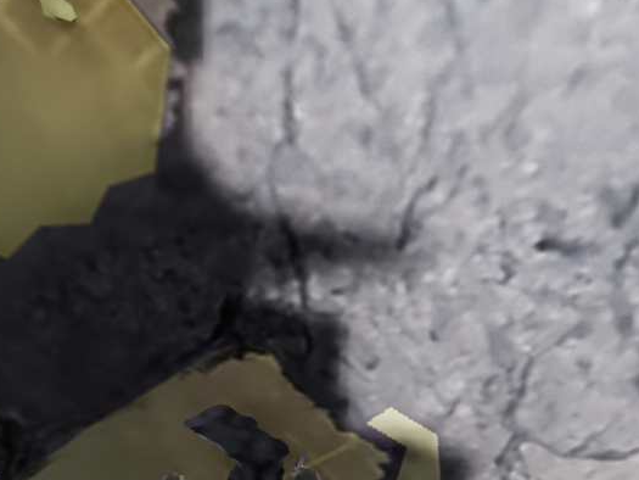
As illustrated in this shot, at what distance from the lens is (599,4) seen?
0.282ft

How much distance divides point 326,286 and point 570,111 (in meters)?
0.052

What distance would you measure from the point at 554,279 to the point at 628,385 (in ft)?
0.108

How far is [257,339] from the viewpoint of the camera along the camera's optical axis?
11.5 centimetres

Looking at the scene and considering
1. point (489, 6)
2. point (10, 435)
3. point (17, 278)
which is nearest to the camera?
point (489, 6)

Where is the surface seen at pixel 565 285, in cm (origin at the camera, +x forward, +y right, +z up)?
(10.9, 4.6, -0.9)

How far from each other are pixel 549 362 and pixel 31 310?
0.108m

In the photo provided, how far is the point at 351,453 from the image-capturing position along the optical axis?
13.1 centimetres

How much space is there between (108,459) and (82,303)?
46 millimetres

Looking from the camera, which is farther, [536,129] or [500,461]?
[500,461]

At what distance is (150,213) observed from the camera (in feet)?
0.330

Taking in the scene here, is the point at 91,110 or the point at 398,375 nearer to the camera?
the point at 91,110

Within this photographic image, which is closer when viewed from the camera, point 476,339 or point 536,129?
point 536,129

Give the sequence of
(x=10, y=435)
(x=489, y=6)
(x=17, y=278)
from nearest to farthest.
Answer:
1. (x=489, y=6)
2. (x=17, y=278)
3. (x=10, y=435)

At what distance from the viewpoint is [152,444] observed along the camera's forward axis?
0.423 ft

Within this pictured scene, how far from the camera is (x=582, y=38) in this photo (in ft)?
0.289

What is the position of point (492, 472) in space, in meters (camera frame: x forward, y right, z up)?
(0.134, 0.040, -0.054)

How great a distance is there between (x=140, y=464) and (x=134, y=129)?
0.277 feet

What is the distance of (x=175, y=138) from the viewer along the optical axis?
94 mm

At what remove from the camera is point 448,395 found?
0.401 feet

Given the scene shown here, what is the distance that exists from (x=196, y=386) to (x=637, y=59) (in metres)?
0.102

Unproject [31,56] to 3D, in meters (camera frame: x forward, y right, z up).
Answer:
(0.087, -0.047, 0.030)

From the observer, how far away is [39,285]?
4.23 inches
